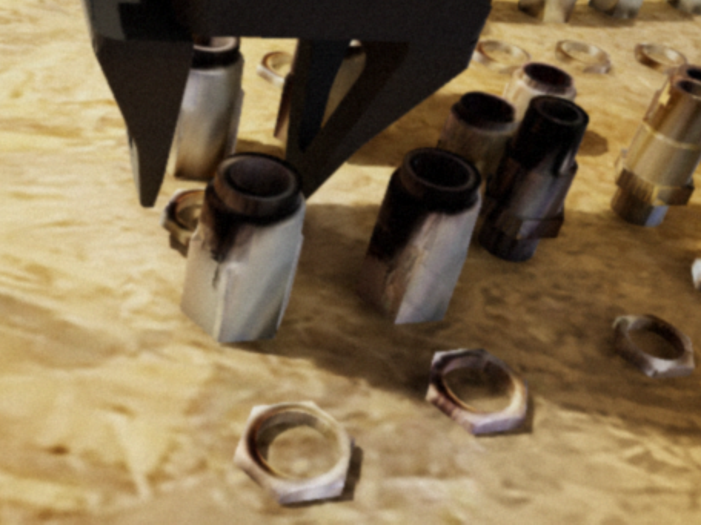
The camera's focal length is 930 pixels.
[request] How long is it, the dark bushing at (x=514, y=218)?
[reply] 5.3 cm
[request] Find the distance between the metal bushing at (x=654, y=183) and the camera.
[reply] 31.3 cm
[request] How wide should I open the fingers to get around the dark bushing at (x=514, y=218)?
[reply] 2.3 cm
